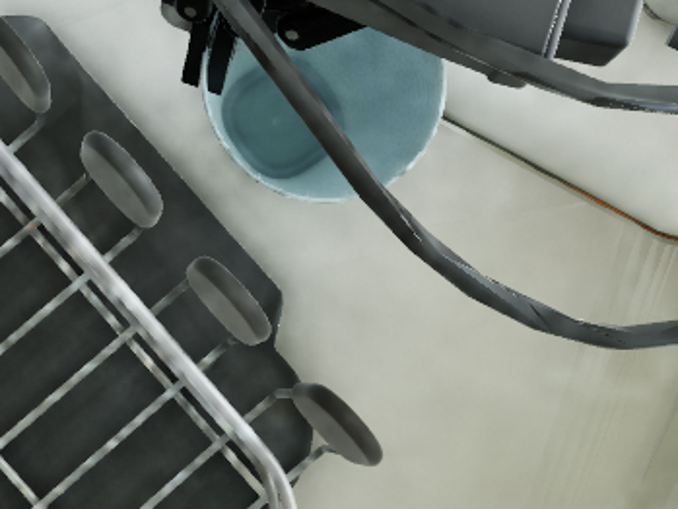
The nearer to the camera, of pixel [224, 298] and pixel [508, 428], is pixel [224, 298].
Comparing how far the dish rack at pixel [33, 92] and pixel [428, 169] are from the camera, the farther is pixel [428, 169].
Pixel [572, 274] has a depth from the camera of 22.3 inches.
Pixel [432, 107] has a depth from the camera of 16.8 inches.
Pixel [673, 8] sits 21.5 inches from the camera.
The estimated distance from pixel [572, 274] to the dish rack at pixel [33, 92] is 11.0 inches.
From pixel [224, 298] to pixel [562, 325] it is 7.0 inches.
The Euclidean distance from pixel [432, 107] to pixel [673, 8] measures 7.2 inches.
